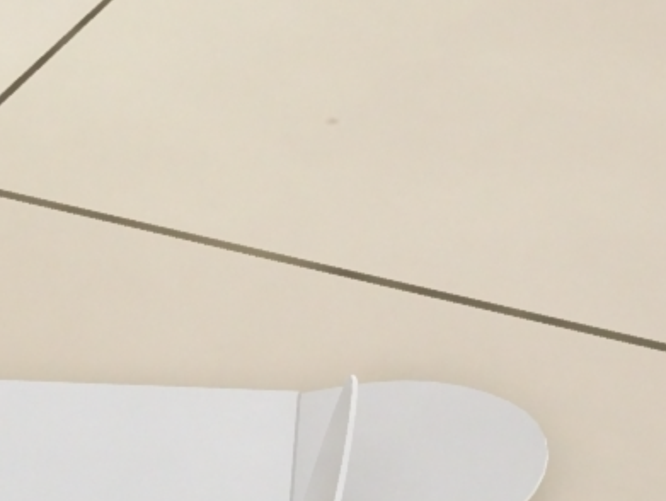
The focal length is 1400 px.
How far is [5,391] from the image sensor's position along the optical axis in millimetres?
384

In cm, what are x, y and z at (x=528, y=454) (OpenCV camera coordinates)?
(4.8, 5.0, 34.0)

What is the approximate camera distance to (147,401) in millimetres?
382

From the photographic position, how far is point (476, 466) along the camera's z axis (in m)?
0.342

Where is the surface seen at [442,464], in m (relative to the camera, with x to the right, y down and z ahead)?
(0.027, 0.053, 0.346)

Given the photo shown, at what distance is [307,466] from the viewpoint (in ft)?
1.186

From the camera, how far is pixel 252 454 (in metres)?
0.366

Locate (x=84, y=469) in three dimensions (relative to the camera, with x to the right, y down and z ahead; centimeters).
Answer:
(-6.4, 5.7, 36.0)

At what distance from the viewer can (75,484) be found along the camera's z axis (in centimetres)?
35.6

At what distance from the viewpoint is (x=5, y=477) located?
1.172ft

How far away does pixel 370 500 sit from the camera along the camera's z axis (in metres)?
0.344

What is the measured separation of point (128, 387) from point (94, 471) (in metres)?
0.033

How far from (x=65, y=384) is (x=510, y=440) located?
0.126 metres

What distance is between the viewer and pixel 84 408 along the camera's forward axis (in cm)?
37.9
